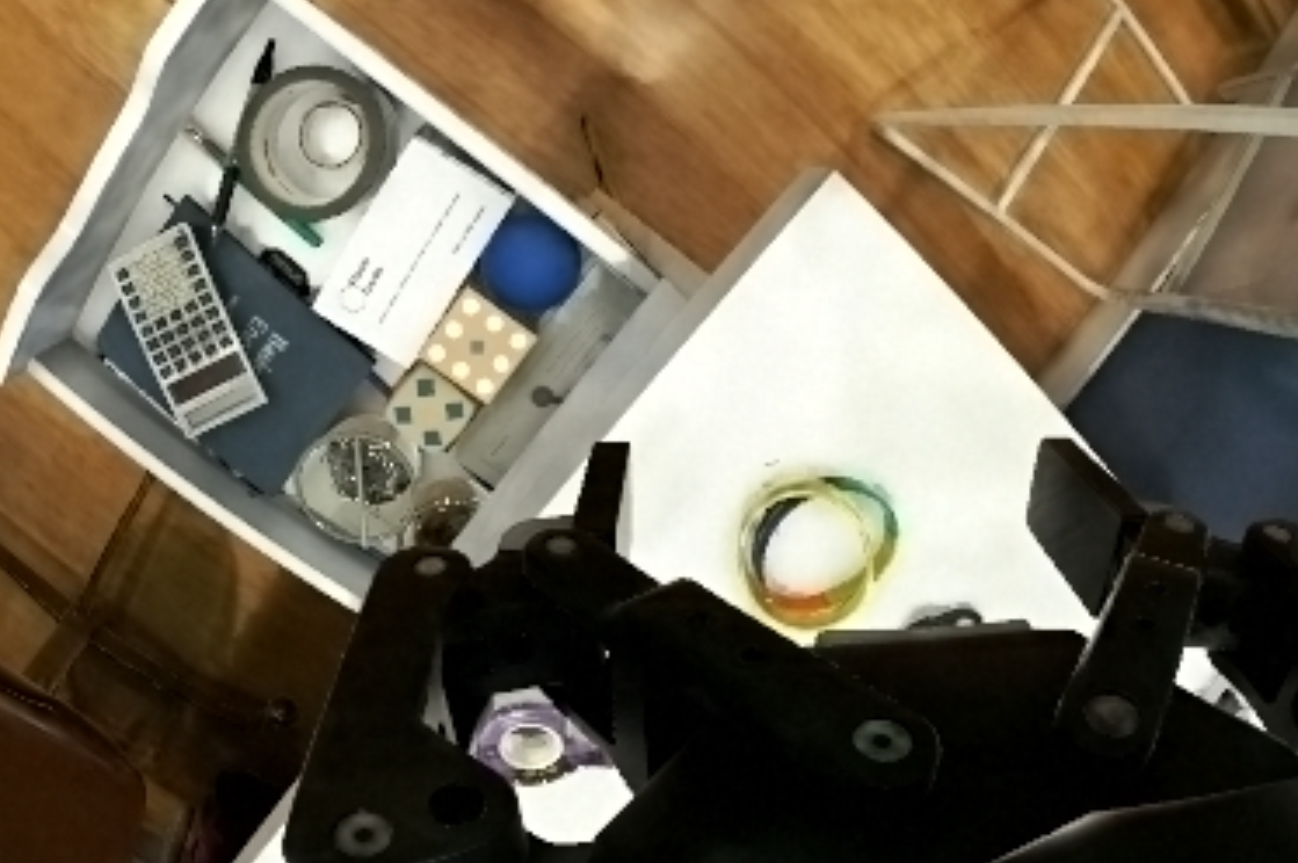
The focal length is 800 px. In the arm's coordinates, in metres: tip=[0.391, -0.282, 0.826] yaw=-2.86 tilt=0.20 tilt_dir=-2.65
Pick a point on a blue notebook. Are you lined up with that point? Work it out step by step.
Blue notebook: pixel (294, 374)
Spot straight below the gripper: (577, 183)
Error right in the picture ≈ -0.230 m
Error up in the picture ≈ -0.082 m
Picture right, in the arm's axes = (cos(yaw), sin(yaw)) = (cos(-2.86), sin(-2.86)) = (-0.961, -0.278)
Picture up, in the arm's axes = (-sin(yaw), cos(yaw)) = (0.278, -0.961)
Move = error right × picture right + error up × picture up = -0.230 × (-0.961, -0.278) + (-0.082) × (0.278, -0.961) = (0.198, 0.143) m
New position = tip + move = (0.391, -0.282) + (0.198, 0.143) = (0.589, -0.139) m
Length of the move = √(0.198² + 0.143²) = 0.244 m
Lined up (within 0.02 m)? 0.244 ≥ 0.02, so no
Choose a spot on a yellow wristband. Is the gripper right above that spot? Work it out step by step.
Yellow wristband: pixel (763, 499)
Spot straight below the gripper: (577, 183)
Error right in the picture ≈ 0.027 m
Error up in the picture ≈ -0.079 m
Picture right, in the arm's axes = (cos(yaw), sin(yaw)) = (cos(-2.86), sin(-2.86)) = (-0.961, -0.278)
Picture up, in the arm's axes = (-sin(yaw), cos(yaw)) = (0.278, -0.961)
Move = error right × picture right + error up × picture up = 0.027 × (-0.961, -0.278) + (-0.079) × (0.278, -0.961) = (-0.048, 0.068) m
New position = tip + move = (0.391, -0.282) + (-0.048, 0.068) = (0.343, -0.214) m
Length of the move = √((-0.048)² + 0.068²) = 0.083 m
Lined up (within 0.02 m)? 0.083 ≥ 0.02, so no
